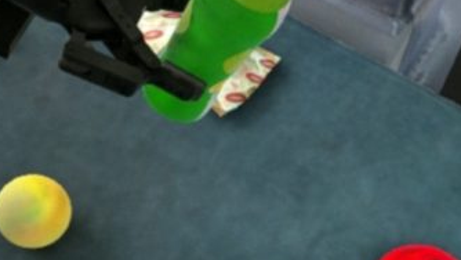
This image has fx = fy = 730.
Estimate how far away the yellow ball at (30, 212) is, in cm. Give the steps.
Actual size ≈ 6.2 cm
Endpoints: (6, 237), (59, 184)
Size in pixels = √((59 − 6)² + (237 − 184)²) = 75 px
Depth = focal length × actual size ÷ size in pixels = 730 × 6.2 ÷ 75 = 60.3 cm
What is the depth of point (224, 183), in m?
0.704
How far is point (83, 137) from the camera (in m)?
0.717
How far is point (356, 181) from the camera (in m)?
0.717
